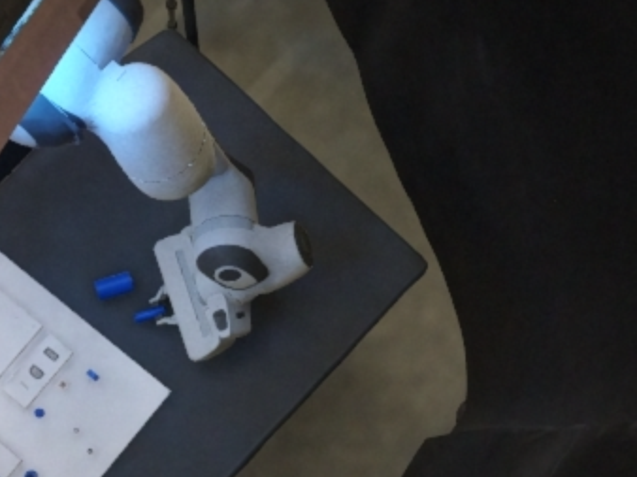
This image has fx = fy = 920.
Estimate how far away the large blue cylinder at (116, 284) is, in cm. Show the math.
Actual span ≈ 5.9 cm
Endpoints: (96, 291), (131, 280)
Apparent span = √((131 − 96)² + (291 − 280)²) = 37 px
Depth = focal length × actual span / apparent span = 920 × 5.9 / 37 = 146.7 cm
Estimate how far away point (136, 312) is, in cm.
150.5
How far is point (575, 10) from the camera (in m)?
1.413
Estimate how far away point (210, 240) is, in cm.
126.4
